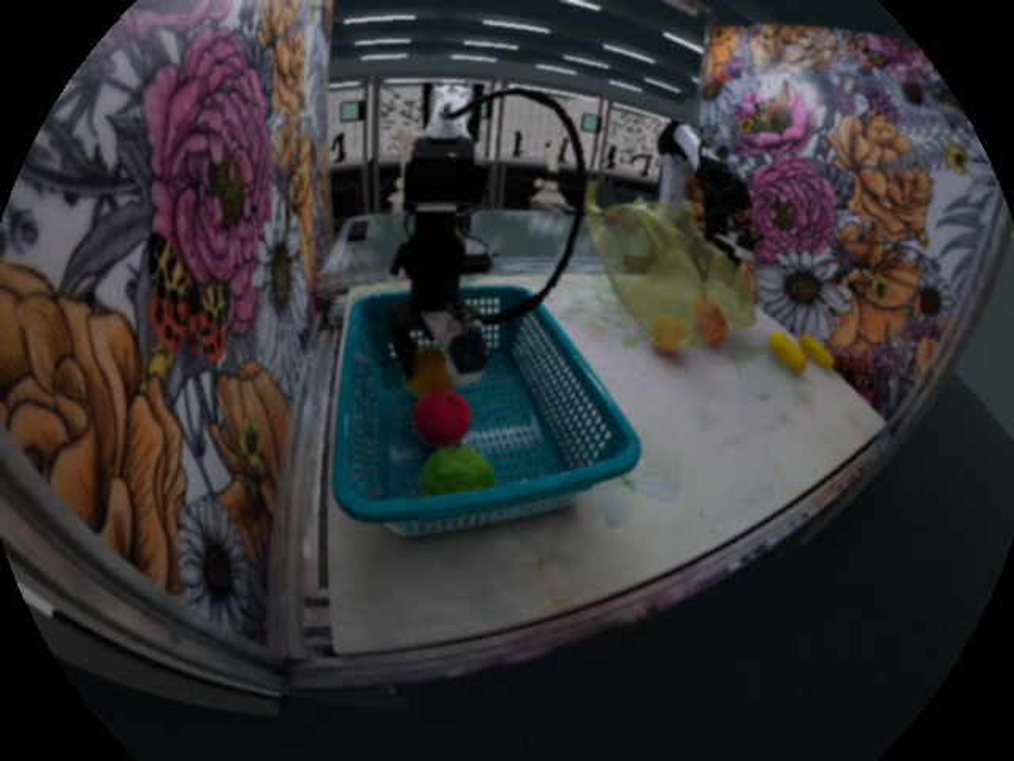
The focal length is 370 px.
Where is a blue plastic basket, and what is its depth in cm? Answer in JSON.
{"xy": [477, 506], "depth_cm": 24.8}
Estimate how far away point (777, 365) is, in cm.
65.1
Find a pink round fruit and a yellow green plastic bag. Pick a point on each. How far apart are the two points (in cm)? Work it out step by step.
Pink round fruit: at (447, 425), depth ~ 38.0 cm
Yellow green plastic bag: at (655, 268), depth ~ 57.2 cm
Gap in the image plane ~ 39.7 cm
Depth gap = 57.2 - 38.0 = 19.2 cm
Distance = sqrt(gap in the image plane**2 + depth gap**2) = sqrt(39.7**2 + 19.2**2) = 44.1 cm
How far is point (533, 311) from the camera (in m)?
0.499
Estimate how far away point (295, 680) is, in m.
0.205
